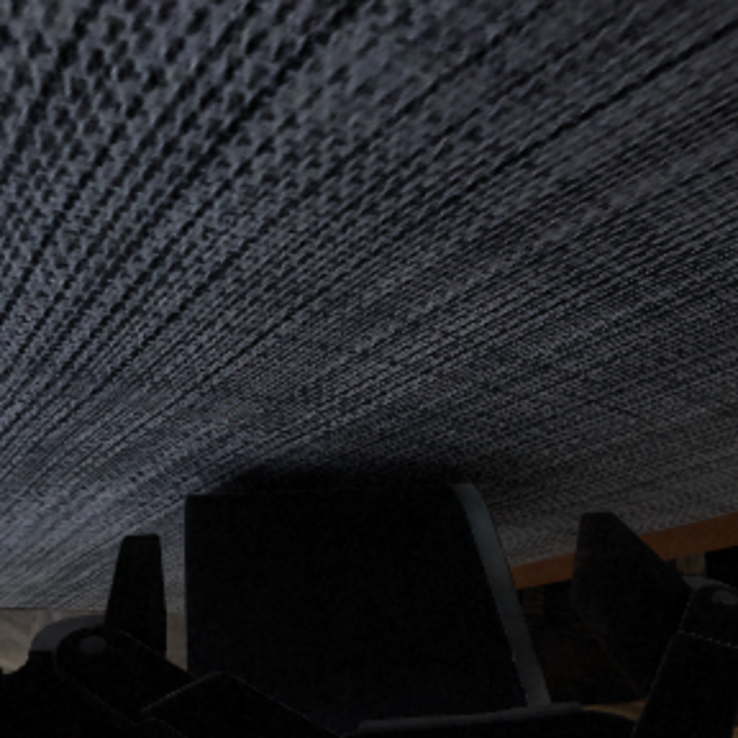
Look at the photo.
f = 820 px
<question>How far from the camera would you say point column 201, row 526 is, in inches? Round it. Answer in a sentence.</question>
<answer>Point column 201, row 526 lies at roughly 7 inches from the camera.</answer>
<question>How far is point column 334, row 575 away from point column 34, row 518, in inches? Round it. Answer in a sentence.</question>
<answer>The estimated distance from point column 34, row 518 to point column 334, row 575 is 4 inches.</answer>
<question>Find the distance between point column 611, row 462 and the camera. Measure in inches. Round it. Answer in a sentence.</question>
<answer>The image puts point column 611, row 462 at a depth of 8 inches.</answer>
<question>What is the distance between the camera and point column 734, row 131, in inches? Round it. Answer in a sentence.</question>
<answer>Seen from the camera, point column 734, row 131 lies at a depth of 3 inches.</answer>
